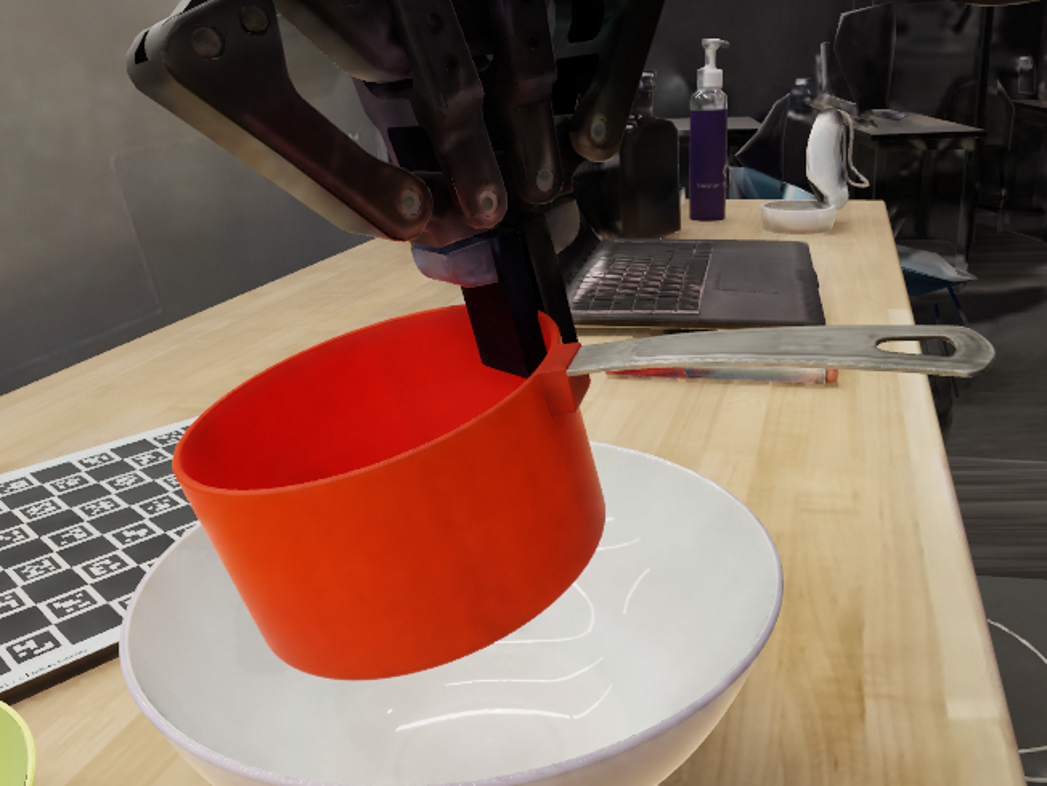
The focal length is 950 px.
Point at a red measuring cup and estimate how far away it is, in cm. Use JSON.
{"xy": [355, 458], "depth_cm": 25.6}
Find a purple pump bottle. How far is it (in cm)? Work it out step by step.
Position in the image: (700, 150)
Endpoints: (707, 221), (709, 38)
Span in the image = sqrt((709 - 707)**2 + (221 - 38)**2) = 183 px
True span ~ 21.7 cm
Depth = focal length * true span / span in the image = 950 * 21.7 / 183 = 112.7 cm
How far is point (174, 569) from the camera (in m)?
0.270
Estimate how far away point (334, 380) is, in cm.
25.0
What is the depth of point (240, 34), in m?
0.169
